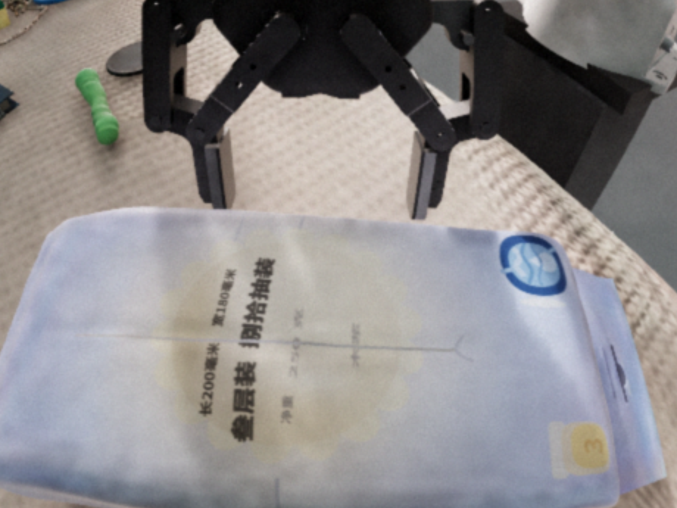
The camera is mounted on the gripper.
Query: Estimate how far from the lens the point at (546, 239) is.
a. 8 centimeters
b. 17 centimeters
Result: b.
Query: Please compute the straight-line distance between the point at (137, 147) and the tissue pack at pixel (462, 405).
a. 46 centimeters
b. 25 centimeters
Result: b.
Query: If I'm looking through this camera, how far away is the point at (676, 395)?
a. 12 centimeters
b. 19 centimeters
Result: b.
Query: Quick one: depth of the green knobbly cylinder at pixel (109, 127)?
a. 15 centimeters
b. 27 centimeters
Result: b.
